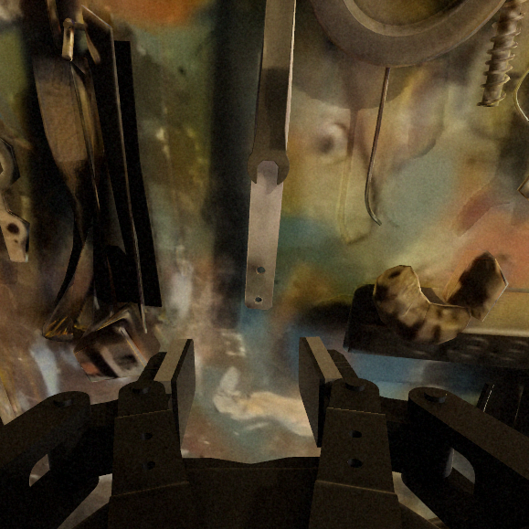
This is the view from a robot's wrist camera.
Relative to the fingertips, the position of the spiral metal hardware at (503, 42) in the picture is higher.
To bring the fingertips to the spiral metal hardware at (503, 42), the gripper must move 5.4 in to the right, 5.4 in up and 4.3 in forward.
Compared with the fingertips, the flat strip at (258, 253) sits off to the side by 0.4 in to the right.
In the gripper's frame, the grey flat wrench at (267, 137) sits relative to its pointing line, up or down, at 3.7 in up.
